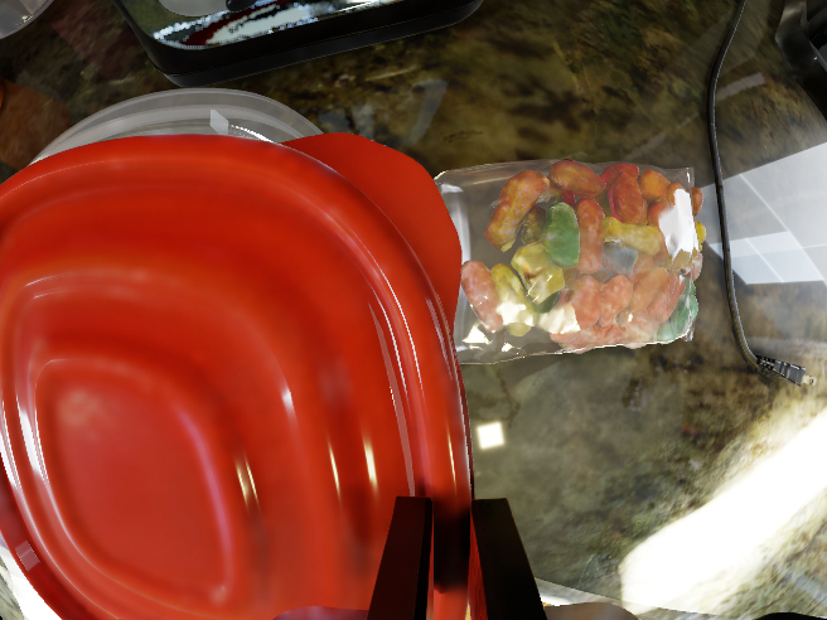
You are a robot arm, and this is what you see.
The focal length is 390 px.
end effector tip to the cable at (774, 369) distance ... 0.204 meters
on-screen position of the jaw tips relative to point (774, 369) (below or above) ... below
